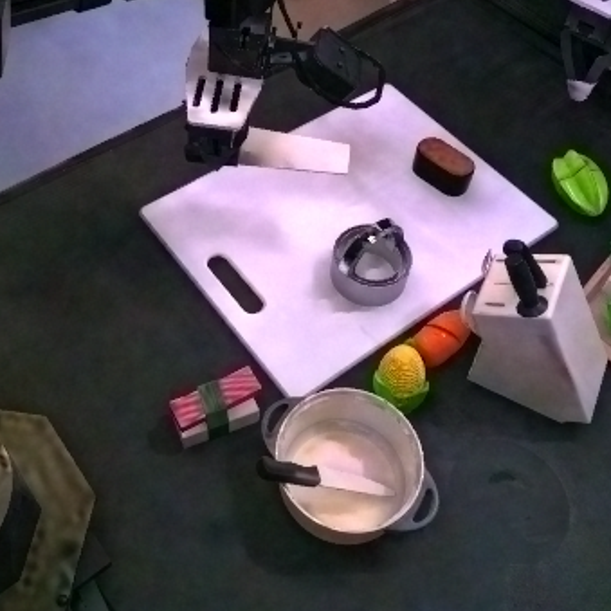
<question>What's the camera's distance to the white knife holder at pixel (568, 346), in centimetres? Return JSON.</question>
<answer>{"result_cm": 63.9}</answer>
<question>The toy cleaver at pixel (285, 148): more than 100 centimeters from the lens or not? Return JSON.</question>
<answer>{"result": false}</answer>
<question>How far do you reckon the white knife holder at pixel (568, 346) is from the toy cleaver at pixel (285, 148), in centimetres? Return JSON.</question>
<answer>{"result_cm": 30.5}</answer>
